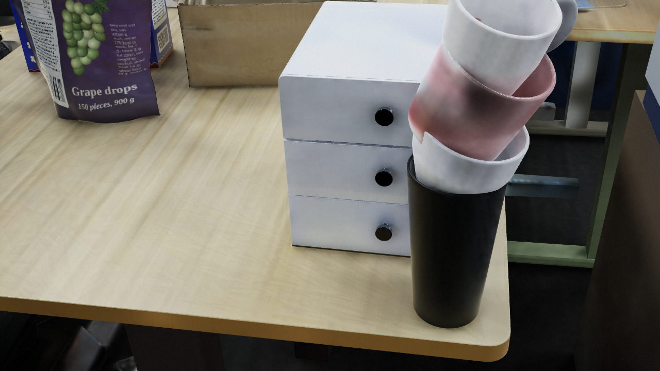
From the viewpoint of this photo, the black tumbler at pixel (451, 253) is 0.477 m away.
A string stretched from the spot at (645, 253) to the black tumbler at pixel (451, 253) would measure 0.760 m.
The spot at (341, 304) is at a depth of 0.549 m.
